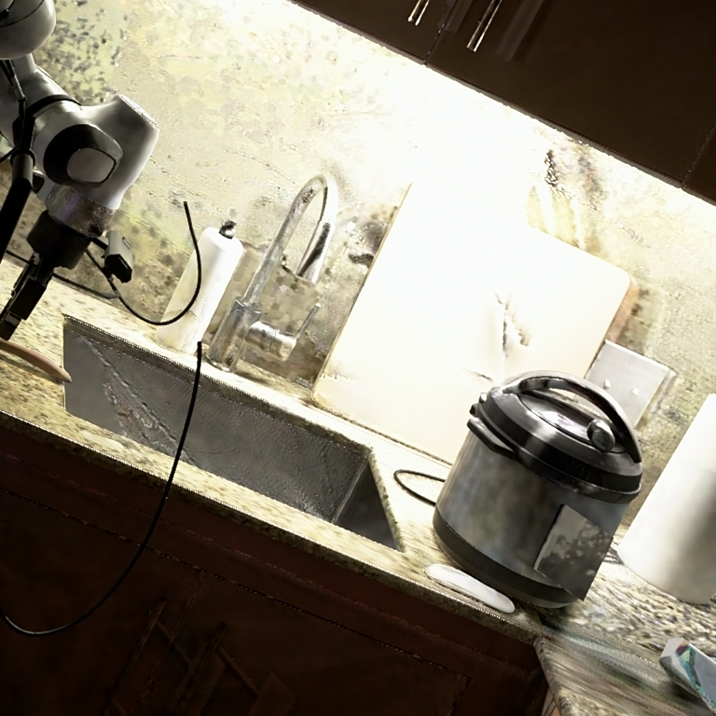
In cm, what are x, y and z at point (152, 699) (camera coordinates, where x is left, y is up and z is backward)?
(27.7, -46.1, -336.2)

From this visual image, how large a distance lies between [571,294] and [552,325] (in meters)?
0.057

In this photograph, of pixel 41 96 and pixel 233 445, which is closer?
pixel 41 96

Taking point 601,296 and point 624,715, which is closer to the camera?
point 624,715

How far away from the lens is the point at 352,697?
3397 millimetres

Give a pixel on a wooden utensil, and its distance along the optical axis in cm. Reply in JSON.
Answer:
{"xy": [11, 349], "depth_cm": 333.6}

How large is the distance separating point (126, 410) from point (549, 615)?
71.2 cm

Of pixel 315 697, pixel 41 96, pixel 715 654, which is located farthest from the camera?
pixel 715 654

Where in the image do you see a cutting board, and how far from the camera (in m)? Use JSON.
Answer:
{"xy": [419, 354], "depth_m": 3.801}

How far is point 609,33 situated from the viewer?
3.403 m

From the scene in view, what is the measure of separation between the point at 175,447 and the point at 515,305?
1.845ft

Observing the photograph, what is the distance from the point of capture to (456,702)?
3.418m

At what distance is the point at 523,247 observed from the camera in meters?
3.792

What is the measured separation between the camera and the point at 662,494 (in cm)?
378.6

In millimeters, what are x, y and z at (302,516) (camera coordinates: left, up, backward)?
(74, -212, -3338)

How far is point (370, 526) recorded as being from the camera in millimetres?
3610

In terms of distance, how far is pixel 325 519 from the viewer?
3.789m

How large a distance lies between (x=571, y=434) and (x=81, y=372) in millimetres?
756

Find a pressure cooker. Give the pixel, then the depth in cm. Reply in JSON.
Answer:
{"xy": [511, 477], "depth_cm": 338.0}

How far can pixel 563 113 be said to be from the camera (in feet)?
11.276
